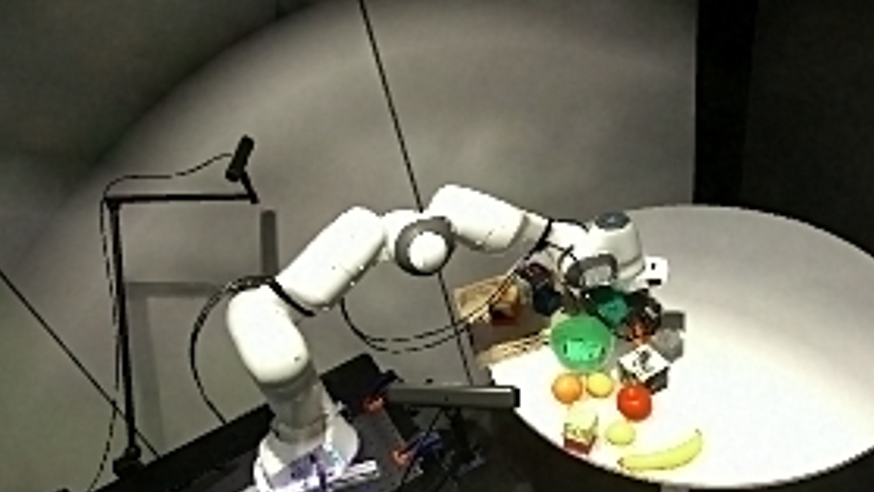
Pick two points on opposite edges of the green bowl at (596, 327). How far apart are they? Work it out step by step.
Actual span ≈ 15.2 cm
Opposite edges: (548, 344), (613, 344)
Apparent span = 613 - 548 = 65 px
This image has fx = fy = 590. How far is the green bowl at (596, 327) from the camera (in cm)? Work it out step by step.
Distance = focal length * actual span / apparent span = 590 * 15.2 / 65 = 138.0 cm
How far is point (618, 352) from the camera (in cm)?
141.9
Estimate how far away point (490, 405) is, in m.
0.721
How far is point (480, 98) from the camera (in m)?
1.759
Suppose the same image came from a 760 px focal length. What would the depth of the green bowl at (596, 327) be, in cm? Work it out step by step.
Distance = focal length * actual span / apparent span = 760 * 15.2 / 65 = 177.7 cm
